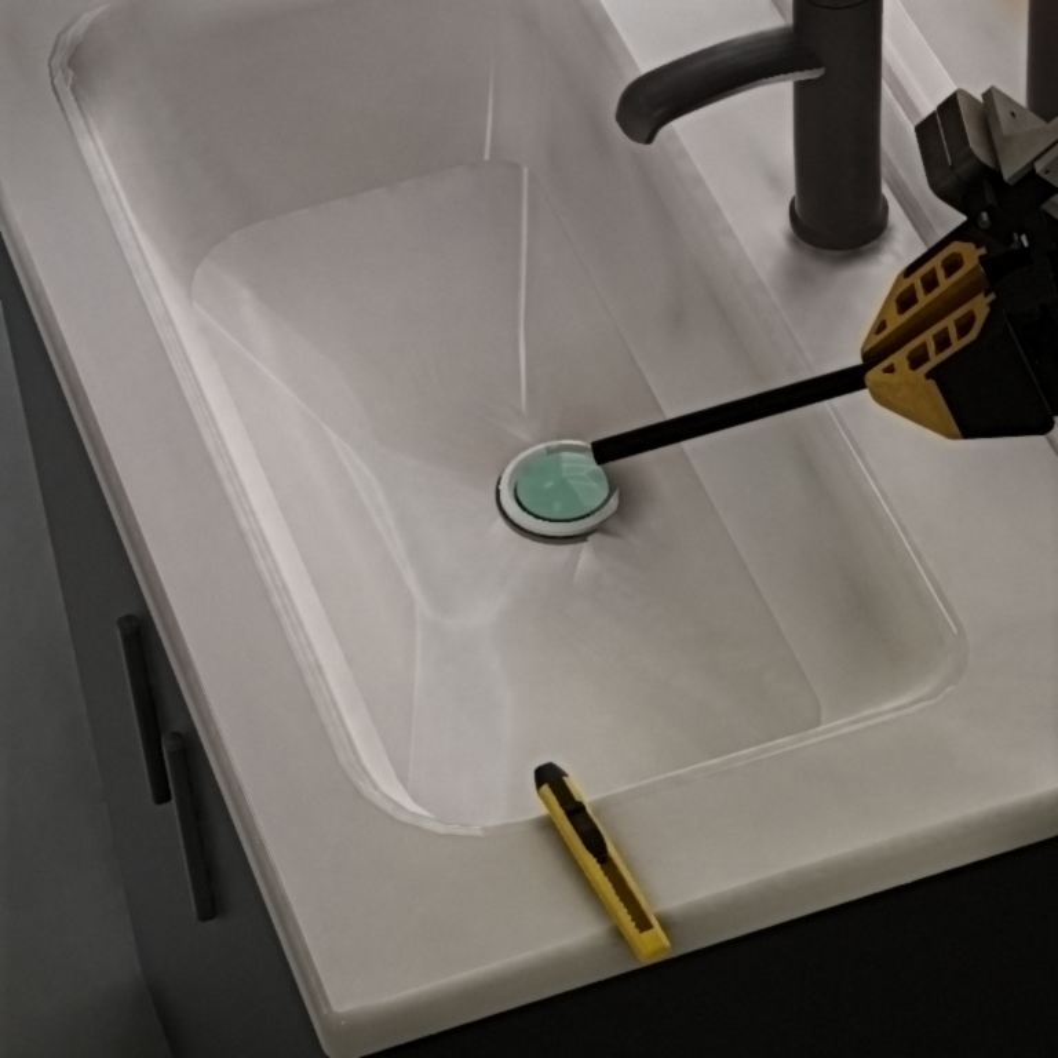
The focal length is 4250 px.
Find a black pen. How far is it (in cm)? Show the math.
Position in the image: (642, 434)
Edge pixels: (593, 453), (864, 375)
Apparent size = √((864 - 593)² + (453 - 375)²) = 282 px
Real size ≈ 10.9 cm
Distance = focal length × real size / apparent size = 4250 × 10.9 / 282 = 164.3 cm
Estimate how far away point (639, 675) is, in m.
1.910
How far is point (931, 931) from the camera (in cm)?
175.9
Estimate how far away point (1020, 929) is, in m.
1.778
